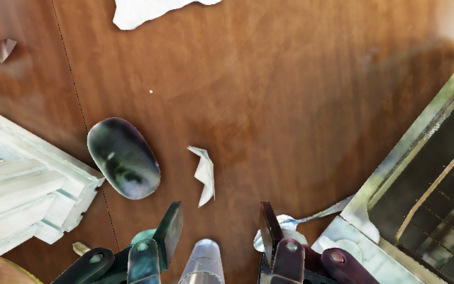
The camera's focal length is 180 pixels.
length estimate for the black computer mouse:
0.098m.
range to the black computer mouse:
0.203m.
